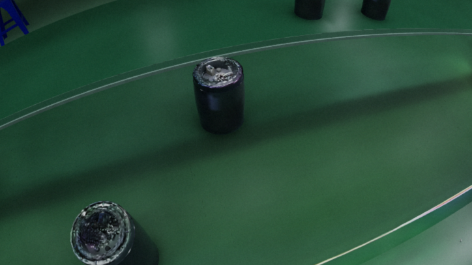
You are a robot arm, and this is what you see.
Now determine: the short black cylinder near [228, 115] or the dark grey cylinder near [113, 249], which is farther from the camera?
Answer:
The more distant is the short black cylinder.
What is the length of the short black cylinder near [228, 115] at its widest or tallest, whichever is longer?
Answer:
It comes to about 111mm.
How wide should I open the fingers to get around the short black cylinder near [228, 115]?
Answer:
I'd estimate 67mm.
